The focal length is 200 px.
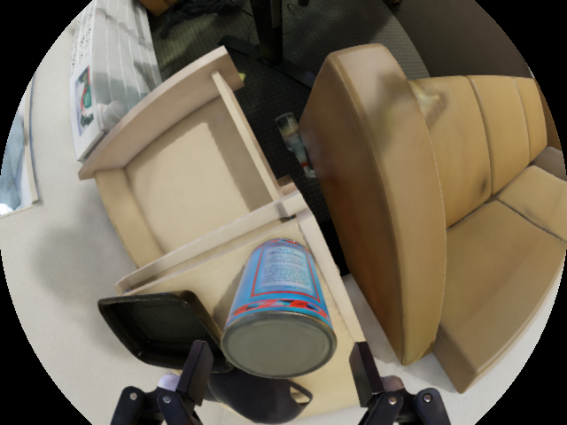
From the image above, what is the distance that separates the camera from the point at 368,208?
1.012 feet

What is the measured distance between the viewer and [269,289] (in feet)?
0.378

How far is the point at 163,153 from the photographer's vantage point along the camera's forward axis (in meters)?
0.357

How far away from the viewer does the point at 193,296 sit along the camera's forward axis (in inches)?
8.28

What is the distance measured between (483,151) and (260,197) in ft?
2.608

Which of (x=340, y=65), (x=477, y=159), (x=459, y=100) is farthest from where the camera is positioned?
(x=477, y=159)

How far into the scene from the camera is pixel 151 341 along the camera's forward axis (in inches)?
9.97

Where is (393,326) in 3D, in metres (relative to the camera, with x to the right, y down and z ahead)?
(0.256, 0.264, 0.353)

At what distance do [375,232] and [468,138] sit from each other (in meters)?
0.530

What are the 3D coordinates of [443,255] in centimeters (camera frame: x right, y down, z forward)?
(27.1, 7.3, 25.1)

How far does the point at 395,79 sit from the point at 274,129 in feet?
2.390

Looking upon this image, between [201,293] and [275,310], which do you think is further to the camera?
[201,293]

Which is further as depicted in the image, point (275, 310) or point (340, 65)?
point (340, 65)

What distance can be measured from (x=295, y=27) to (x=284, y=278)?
3.872 feet

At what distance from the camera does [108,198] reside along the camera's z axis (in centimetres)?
29.5

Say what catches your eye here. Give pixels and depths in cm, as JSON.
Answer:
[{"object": "blue can", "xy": [273, 336], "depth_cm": 10.1}, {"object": "bottle", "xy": [290, 135], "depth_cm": 78.8}]

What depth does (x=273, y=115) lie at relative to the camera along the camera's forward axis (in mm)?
843

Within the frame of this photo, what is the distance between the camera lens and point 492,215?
421 mm
